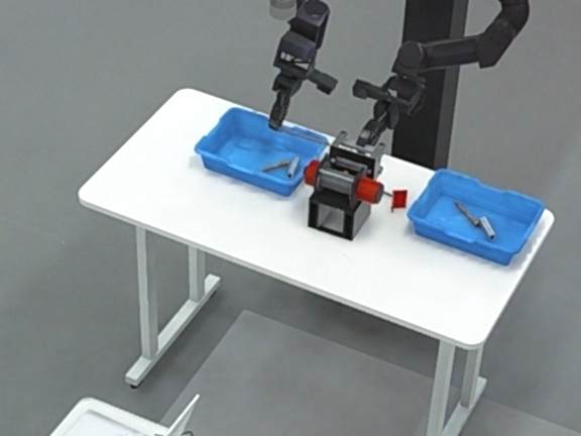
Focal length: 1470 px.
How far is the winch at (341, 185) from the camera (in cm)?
393.7
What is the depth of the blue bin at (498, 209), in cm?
398.6
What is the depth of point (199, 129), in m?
4.274
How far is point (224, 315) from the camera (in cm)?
476.8
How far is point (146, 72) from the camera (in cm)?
575.9
